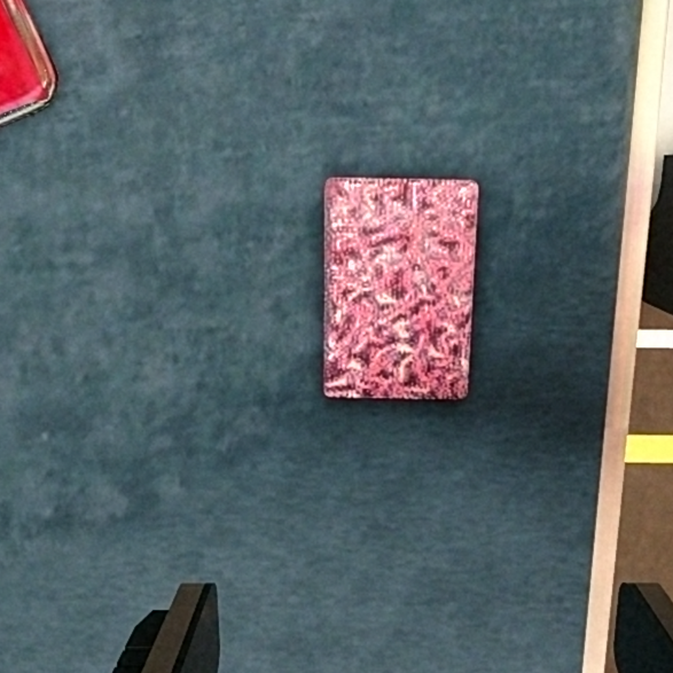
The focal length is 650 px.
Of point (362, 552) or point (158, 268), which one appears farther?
point (362, 552)

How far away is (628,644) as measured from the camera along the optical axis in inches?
5.25

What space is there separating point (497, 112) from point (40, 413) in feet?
0.733

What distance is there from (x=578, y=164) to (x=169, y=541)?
234 millimetres

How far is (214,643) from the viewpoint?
0.140 metres

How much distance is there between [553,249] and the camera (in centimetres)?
25.3

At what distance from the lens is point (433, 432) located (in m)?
0.274

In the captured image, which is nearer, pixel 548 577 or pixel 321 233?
pixel 321 233

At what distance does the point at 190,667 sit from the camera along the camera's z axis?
4.73 inches

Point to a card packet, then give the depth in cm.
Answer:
(404, 242), 24.8 cm

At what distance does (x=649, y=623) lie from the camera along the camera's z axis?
0.123 metres

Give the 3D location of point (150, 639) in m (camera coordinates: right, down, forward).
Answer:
(-0.035, 0.057, 0.127)

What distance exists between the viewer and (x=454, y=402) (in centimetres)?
27.1

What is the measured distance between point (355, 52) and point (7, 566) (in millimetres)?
266

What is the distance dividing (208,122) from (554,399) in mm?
179

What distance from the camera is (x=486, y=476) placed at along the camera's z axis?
0.913ft

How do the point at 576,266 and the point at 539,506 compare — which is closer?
the point at 576,266

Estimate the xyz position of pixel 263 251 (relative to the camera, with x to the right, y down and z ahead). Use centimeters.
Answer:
(-2.9, -3.4, 25.8)
